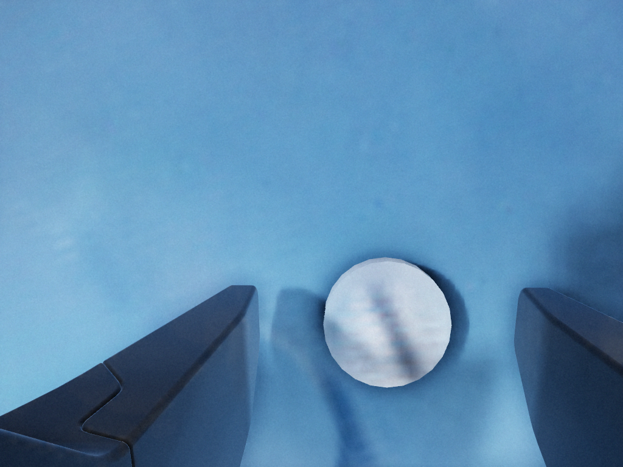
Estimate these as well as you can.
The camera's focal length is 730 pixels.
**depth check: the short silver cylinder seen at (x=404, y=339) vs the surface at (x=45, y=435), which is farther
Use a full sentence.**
Of the short silver cylinder seen at (x=404, y=339) and the surface at (x=45, y=435), the one with the larger depth is the short silver cylinder seen at (x=404, y=339).

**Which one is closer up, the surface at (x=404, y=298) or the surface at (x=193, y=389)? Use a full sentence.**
Looking at the surface at (x=404, y=298) and the surface at (x=193, y=389), what sits nearer the lens is the surface at (x=193, y=389).

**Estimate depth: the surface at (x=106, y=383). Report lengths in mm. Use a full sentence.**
In this image, the depth of the surface at (x=106, y=383) is roughly 72 millimetres.

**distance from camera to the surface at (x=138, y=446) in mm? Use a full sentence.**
Along the camera's viewing axis, the surface at (x=138, y=446) is 62 millimetres out.

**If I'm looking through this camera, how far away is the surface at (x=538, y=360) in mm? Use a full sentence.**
The camera sees the surface at (x=538, y=360) at a depth of 98 millimetres.

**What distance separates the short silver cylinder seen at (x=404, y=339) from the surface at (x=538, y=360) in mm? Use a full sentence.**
The direct distance between the short silver cylinder seen at (x=404, y=339) and the surface at (x=538, y=360) works out to 23 millimetres.

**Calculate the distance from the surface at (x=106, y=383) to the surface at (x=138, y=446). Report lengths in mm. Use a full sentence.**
From the surface at (x=106, y=383) to the surface at (x=138, y=446) it is 12 millimetres.

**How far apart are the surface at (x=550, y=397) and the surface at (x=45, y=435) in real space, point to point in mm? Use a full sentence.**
In the real scene, the surface at (x=550, y=397) and the surface at (x=45, y=435) are separated by 63 millimetres, point to point.

